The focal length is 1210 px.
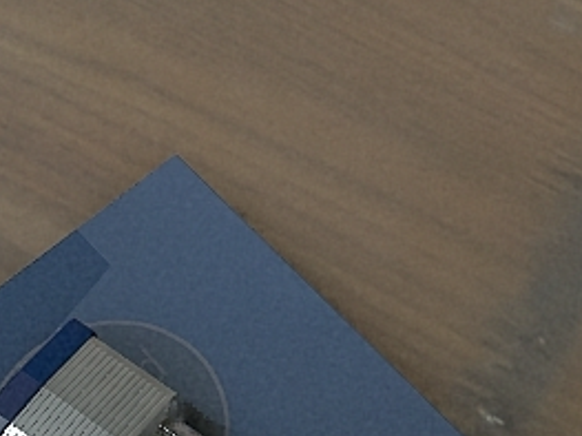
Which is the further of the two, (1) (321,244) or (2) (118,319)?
(1) (321,244)

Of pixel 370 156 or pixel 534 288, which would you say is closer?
pixel 534 288

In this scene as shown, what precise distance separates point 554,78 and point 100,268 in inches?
6.50

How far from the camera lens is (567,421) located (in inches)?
13.75

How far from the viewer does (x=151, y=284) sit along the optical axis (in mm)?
352

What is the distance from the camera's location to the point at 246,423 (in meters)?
0.330

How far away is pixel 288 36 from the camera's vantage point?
1.384 ft

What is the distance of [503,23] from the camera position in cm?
41.9

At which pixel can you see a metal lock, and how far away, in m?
[65, 408], 0.308 m

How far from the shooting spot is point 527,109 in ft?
1.317

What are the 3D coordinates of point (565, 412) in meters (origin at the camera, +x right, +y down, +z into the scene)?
(0.080, 0.057, 0.351)

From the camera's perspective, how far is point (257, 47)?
420 mm

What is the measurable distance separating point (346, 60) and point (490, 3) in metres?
0.056

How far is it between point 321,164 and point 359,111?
2.4cm

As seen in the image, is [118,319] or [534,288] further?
[534,288]

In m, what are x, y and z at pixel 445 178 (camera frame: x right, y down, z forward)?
(0.050, -0.013, 0.391)

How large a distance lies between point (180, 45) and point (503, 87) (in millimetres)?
112

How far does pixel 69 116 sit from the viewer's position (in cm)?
41.1
